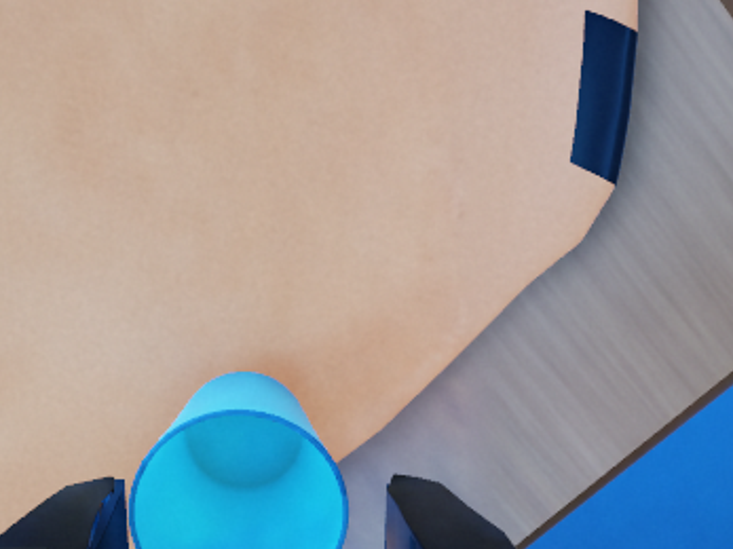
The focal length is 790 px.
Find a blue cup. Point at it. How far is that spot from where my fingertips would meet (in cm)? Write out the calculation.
Where the fingertips would meet: pixel (255, 529), depth: about 16.3 cm
Blue cup: pixel (216, 507), depth: about 19.1 cm
Forward = object depth - fingertip depth = 19.1 - 16.3 = 2.8 cm
Right of the fingertips: about -1.0 cm
Down from the fingertips: about 0.1 cm
Straight-line distance = sqrt(forward^2 + right^2 + down^2) = sqrt(2.8^2 + (-1.0)^2 + 0.1^2) = 3.0 cm
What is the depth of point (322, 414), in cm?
20.2
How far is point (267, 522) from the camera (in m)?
0.185
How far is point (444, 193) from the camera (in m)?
0.190
